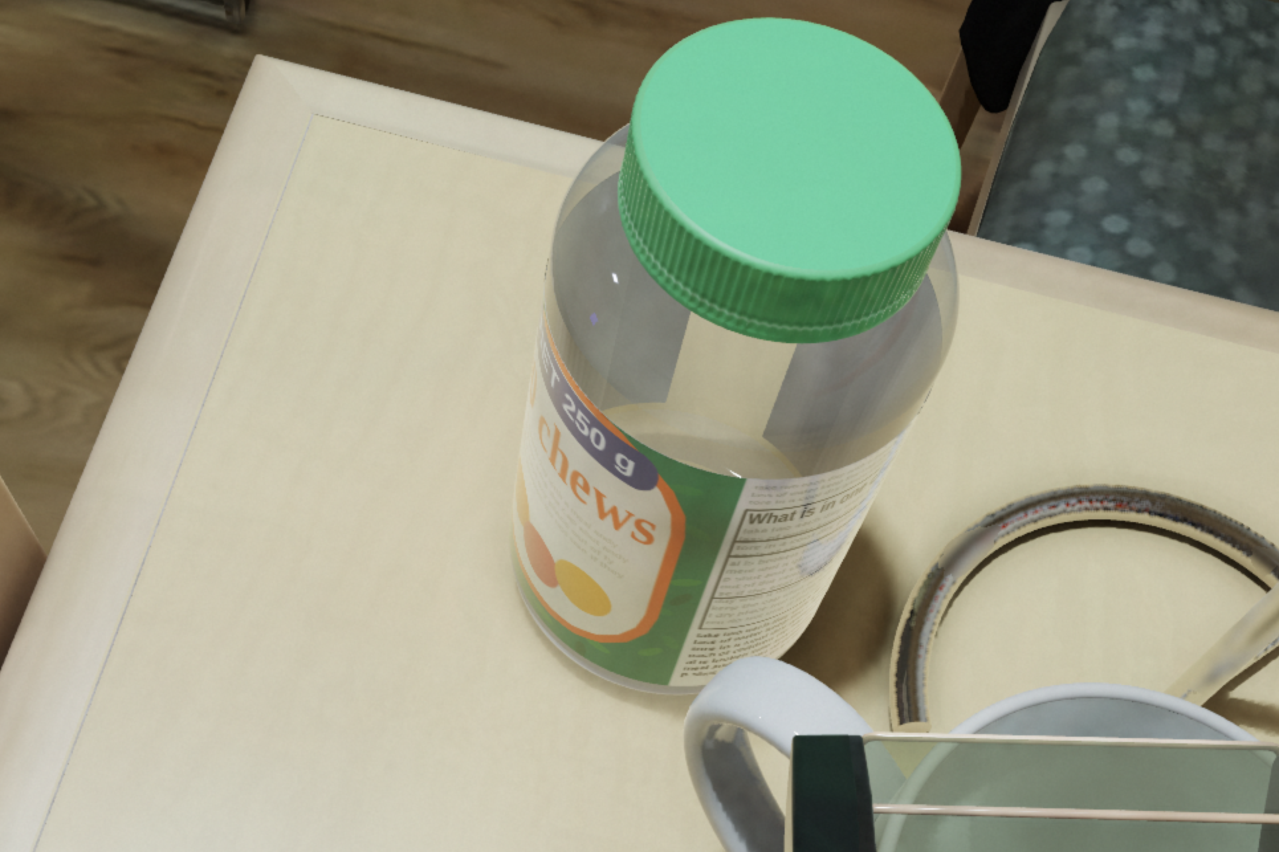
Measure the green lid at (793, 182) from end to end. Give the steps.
Physical span ≈ 5.6 cm
Edges: (629, 128), (943, 233)
Span in pixels = sqrt((943 - 629)^2 + (233 - 128)^2) = 331 px
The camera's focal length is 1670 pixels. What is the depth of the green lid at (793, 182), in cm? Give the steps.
Distance from the camera = focal length * physical span / span in pixels = 1670 * 5.6 / 331 = 28.3 cm
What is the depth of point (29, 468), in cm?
125.5
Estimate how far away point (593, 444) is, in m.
0.32
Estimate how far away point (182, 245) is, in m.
0.45
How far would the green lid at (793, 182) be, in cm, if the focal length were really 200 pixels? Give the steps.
Distance from the camera = focal length * physical span / span in pixels = 200 * 5.6 / 331 = 3.4 cm
